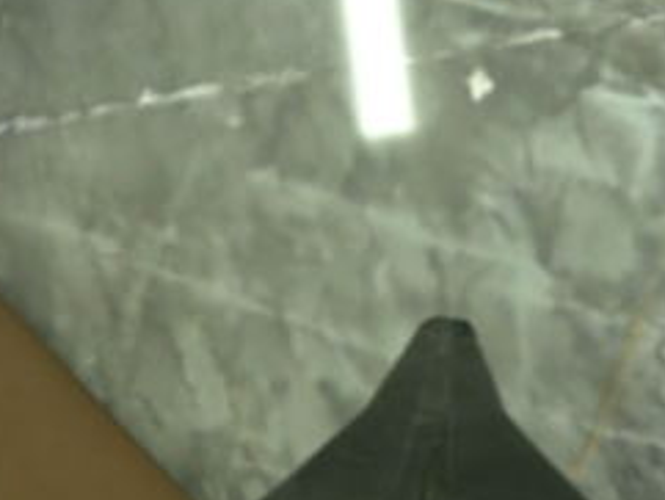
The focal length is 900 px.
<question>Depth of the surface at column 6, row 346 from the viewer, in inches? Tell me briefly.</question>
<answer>Its depth is about 9.0 inches.</answer>
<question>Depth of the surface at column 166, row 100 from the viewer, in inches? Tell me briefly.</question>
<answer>Its depth is about 9.0 inches.</answer>
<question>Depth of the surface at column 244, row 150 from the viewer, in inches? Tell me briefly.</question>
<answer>Its depth is about 8.7 inches.</answer>
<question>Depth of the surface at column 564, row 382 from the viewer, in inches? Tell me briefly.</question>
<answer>Its depth is about 7.6 inches.</answer>
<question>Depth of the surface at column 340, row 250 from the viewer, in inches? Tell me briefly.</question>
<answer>Its depth is about 8.4 inches.</answer>
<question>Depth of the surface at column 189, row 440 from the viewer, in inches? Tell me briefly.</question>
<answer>Its depth is about 9.0 inches.</answer>
